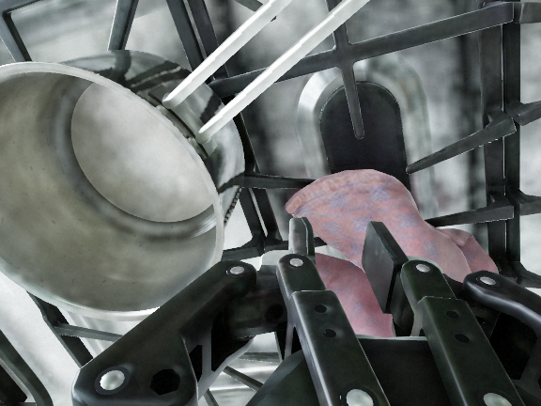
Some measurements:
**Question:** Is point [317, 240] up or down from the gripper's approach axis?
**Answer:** down

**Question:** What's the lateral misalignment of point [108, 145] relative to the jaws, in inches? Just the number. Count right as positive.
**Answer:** -6.2

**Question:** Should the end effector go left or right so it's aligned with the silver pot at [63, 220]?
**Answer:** left

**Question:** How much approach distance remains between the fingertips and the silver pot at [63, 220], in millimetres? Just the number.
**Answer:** 143

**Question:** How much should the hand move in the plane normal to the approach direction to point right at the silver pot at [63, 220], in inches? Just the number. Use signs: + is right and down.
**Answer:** (-7.7, 1.9)

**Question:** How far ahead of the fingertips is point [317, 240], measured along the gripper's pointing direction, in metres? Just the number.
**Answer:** 0.160

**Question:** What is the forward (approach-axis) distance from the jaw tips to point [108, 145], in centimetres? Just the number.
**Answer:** 16.5

